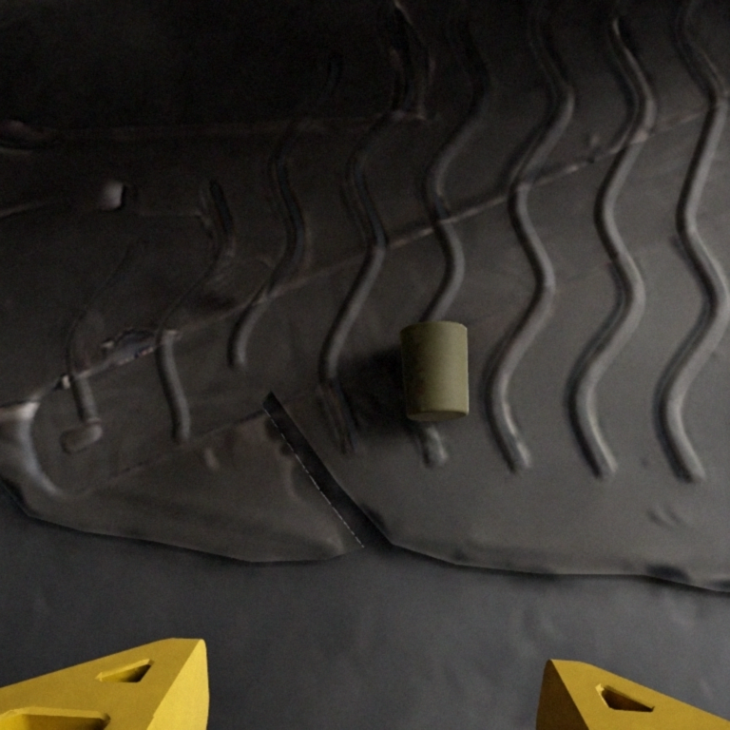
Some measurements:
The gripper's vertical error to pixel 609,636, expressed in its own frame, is 2.9 cm down.
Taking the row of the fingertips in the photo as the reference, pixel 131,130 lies above it.
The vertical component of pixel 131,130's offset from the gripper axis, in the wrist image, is 6.1 cm up.
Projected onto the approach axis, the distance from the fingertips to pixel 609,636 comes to 3.8 cm.
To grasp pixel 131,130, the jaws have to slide left.
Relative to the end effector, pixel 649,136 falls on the right.
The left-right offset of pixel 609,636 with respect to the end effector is 4.5 cm right.
